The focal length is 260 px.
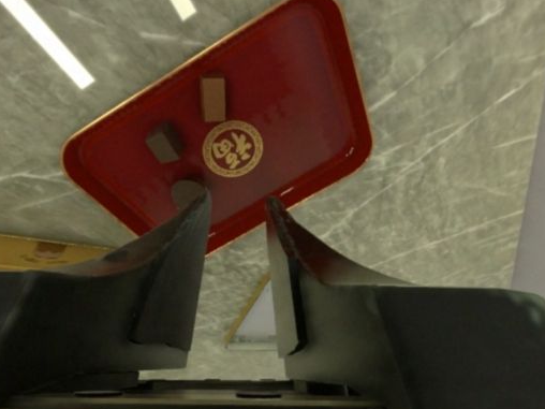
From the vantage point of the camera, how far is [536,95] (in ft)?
1.042

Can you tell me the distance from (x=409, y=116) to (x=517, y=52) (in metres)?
0.118

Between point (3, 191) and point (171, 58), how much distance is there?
0.179 meters

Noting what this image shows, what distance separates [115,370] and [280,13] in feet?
0.727

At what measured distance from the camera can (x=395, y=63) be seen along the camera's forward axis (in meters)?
0.241

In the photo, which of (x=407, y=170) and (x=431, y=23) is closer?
(x=431, y=23)

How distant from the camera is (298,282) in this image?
0.074 metres

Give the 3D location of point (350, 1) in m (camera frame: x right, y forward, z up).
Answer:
(0.059, 0.198, 0.158)

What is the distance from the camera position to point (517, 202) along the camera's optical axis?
438 mm

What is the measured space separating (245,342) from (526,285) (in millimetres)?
550

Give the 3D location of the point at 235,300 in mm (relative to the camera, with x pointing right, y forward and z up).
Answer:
(-55, 377, -131)

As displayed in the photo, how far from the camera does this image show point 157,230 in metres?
0.091

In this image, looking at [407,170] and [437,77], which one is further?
[407,170]

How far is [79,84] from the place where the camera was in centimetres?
17.2

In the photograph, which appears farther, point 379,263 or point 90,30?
point 379,263

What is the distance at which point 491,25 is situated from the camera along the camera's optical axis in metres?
0.248

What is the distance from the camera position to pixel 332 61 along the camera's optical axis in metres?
0.218
